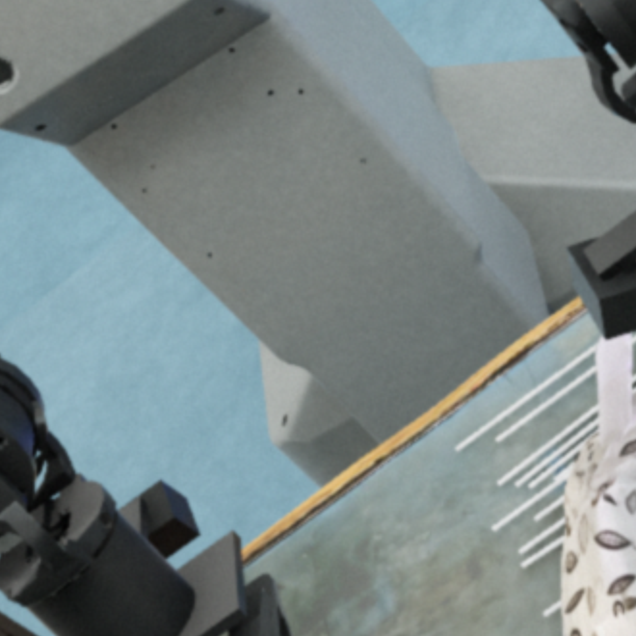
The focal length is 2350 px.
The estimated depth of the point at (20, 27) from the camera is 59.3 in.
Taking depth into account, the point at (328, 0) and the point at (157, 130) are 6.9 in apart.
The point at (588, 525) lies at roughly 40.9 in from the camera.
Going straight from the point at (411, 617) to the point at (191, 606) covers 5.9 in.
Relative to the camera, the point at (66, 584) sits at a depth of 39.4 in.
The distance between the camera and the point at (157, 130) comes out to 64.6 in.
